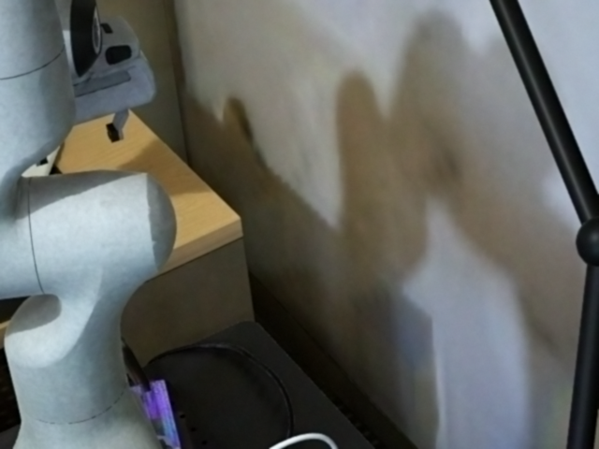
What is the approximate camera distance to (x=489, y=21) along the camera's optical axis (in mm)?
2582

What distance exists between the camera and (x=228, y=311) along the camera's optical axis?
2692 millimetres

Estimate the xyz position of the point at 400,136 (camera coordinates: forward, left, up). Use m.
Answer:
(2.919, -0.135, 0.118)

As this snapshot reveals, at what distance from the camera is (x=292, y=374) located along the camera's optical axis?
2433mm

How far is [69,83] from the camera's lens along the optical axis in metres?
1.947

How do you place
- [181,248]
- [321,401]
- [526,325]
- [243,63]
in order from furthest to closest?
[243,63], [526,325], [181,248], [321,401]

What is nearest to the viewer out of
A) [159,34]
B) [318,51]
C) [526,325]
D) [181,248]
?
[181,248]

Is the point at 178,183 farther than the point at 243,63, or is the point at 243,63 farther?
the point at 243,63

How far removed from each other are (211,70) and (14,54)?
1.553 meters

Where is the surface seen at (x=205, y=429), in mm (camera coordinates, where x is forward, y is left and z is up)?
(2366, 102, -223)

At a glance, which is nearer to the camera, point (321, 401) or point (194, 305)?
point (321, 401)

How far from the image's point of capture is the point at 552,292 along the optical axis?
2.714 m

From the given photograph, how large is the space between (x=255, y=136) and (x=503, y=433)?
658 millimetres

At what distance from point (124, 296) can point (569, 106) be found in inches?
27.11

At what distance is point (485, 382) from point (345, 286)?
37.4cm

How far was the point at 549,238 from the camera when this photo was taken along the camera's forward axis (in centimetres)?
266.4

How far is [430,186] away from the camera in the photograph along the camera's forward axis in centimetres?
289.8

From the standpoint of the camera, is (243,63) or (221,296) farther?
(243,63)

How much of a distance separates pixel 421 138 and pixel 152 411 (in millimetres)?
682

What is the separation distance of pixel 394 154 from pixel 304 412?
0.661 metres

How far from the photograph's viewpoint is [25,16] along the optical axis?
187.4 cm

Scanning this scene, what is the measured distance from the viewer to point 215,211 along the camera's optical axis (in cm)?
263.4

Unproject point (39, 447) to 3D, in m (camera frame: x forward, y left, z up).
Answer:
(2.145, 0.255, -0.219)
